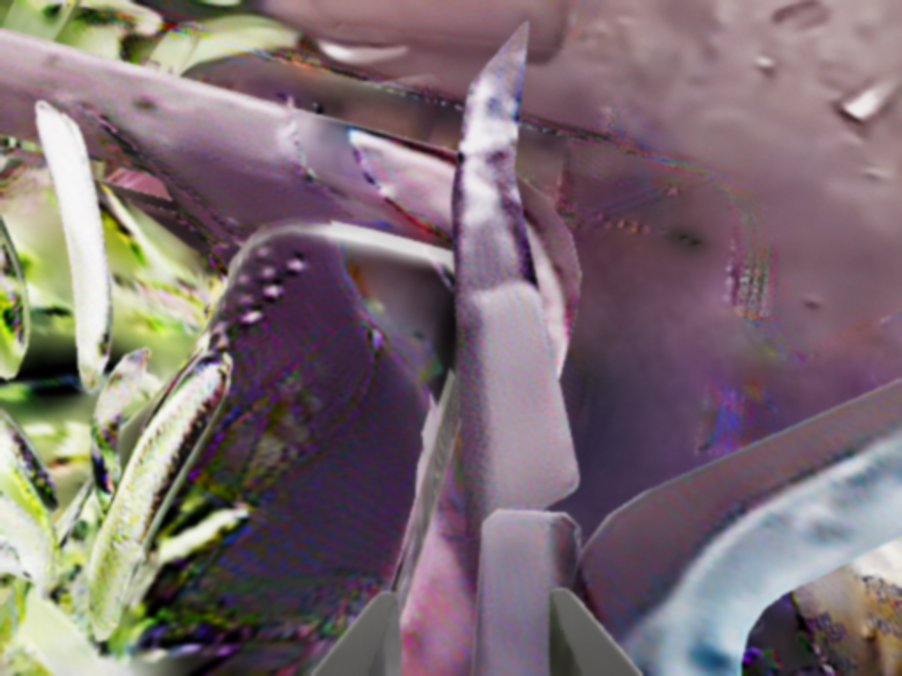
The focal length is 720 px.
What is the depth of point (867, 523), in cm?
14.1
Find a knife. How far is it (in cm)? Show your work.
Location: (501, 493)
Edges: (458, 351), (551, 347)
Apparent size = √((551 − 458)² + (351 − 347)²) = 93 px
True size ≈ 2.1 cm
Distance from the camera = focal length × true size / apparent size = 720 × 2.1 / 93 = 16.3 cm
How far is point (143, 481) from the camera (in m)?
0.138
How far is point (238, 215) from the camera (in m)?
0.212
